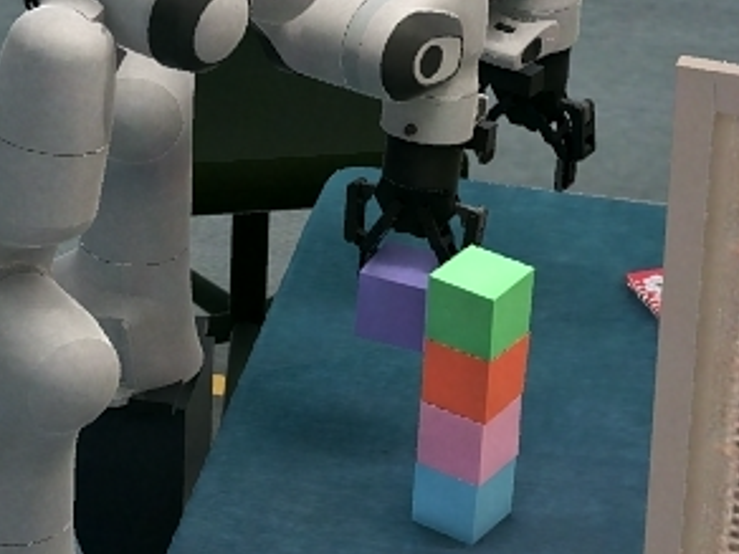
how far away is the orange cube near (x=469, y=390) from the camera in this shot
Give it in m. 4.18 meters
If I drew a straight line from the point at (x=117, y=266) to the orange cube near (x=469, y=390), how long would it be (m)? 0.42 meters
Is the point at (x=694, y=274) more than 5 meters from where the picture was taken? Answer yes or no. No
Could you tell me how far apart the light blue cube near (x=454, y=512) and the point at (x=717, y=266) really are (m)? 1.12 meters
